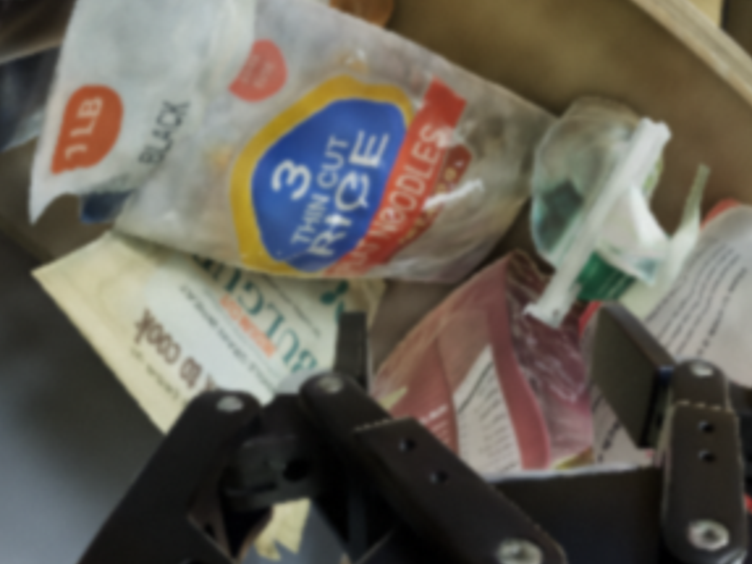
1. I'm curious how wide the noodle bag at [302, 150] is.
12 cm, roughly.
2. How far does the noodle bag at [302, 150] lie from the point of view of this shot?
Roughly 28 cm from the viewpoint.
